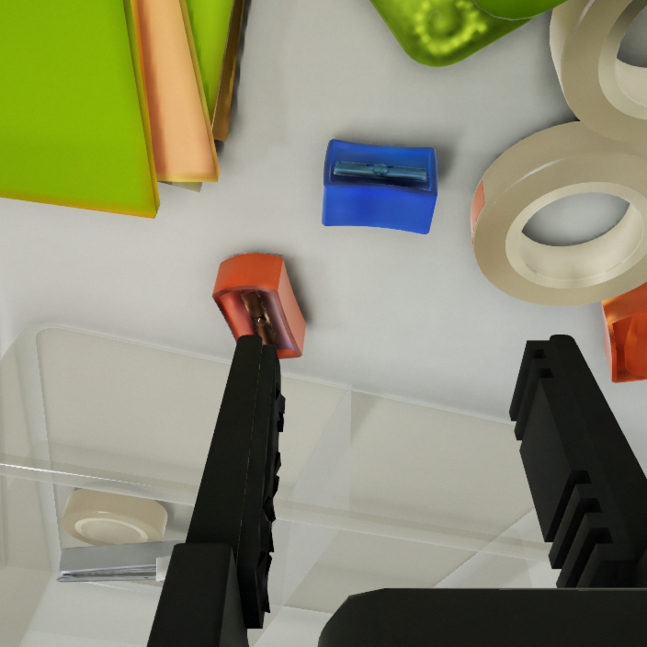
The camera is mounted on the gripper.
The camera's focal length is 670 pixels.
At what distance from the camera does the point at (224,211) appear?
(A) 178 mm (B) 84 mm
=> (A)
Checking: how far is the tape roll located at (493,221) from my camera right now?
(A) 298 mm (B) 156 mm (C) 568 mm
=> (B)
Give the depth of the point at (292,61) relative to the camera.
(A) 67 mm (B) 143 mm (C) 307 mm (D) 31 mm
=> (B)
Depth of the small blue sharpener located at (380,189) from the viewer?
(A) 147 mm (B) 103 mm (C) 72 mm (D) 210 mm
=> (A)
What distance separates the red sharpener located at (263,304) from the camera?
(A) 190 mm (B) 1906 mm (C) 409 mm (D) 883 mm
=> (A)
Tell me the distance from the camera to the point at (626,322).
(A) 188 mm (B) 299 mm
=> (A)
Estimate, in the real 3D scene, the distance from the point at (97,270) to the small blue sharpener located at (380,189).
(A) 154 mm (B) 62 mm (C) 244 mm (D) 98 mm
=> (D)
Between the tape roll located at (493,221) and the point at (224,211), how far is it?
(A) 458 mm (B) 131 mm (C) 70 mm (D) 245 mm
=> (C)
